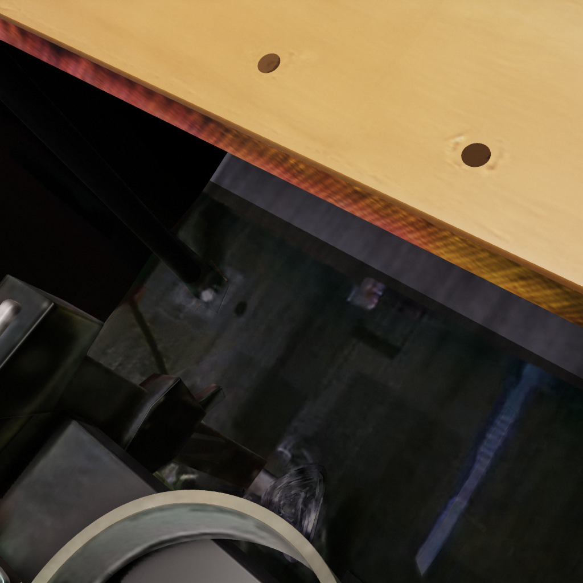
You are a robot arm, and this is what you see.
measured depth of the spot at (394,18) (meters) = 0.230
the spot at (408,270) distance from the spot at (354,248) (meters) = 0.102
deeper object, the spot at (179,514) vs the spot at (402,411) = spot at (402,411)
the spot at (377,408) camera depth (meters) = 1.050
